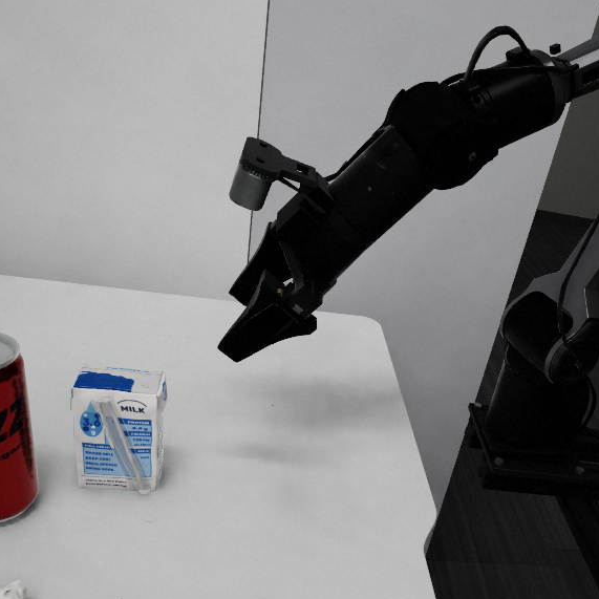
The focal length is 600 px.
The estimated depth of pixel (116, 250) from the camera is 88cm.
From where the picture was taken, pixel (415, 81) is about 80cm away.
Seen from the camera, of pixel (180, 338) and pixel (573, 292) the further one is pixel (180, 338).
